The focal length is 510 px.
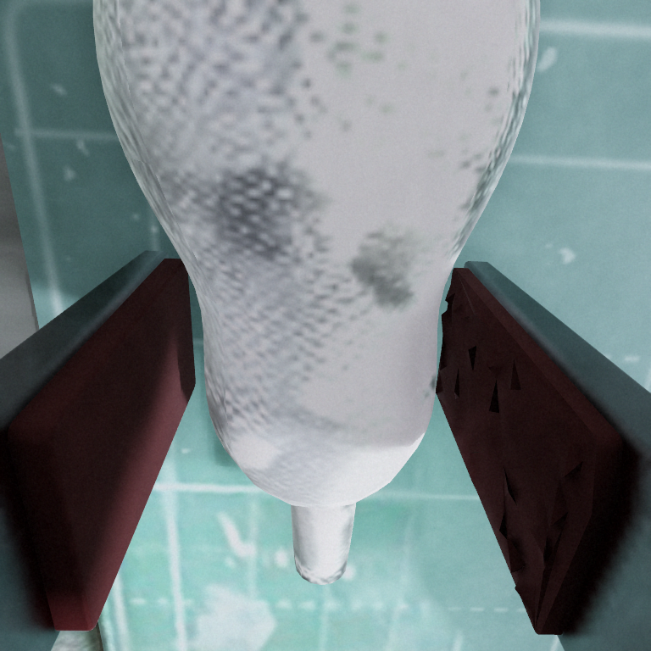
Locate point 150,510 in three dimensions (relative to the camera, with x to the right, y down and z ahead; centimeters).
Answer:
(-4.0, 4.3, 11.8)

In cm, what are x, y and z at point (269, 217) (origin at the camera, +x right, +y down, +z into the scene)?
(-0.5, -1.0, 4.6)

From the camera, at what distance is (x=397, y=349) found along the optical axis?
0.059 m

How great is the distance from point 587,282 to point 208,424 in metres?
0.081

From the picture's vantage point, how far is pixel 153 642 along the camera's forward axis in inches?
5.39

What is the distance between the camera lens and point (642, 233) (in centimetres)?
9.4

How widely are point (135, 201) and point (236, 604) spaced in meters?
0.103

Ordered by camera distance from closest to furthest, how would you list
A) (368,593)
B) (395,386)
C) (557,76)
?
(395,386)
(557,76)
(368,593)

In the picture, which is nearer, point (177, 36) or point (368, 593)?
point (177, 36)

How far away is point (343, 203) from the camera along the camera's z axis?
44mm

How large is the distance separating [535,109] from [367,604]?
120 mm

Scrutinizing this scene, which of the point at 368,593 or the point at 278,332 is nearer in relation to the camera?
the point at 278,332

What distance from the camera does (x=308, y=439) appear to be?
2.35 inches

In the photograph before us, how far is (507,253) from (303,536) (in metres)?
0.063

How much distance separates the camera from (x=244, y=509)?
119 mm

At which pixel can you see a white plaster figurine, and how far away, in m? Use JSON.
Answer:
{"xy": [313, 335], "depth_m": 0.054}

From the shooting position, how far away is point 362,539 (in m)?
0.123

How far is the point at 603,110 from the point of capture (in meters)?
0.085
